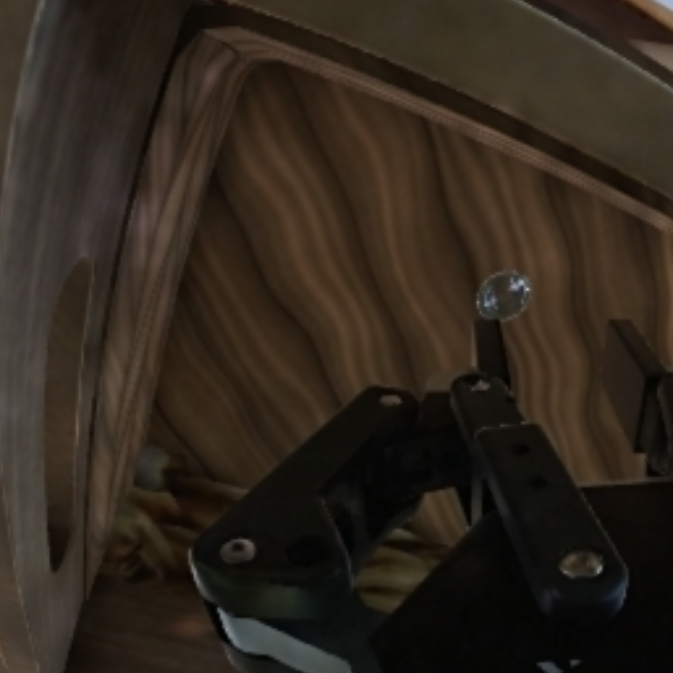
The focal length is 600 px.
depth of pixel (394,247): 0.181 m
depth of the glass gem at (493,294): 0.178 m
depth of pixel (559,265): 0.183 m
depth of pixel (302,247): 0.182 m
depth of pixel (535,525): 0.075 m
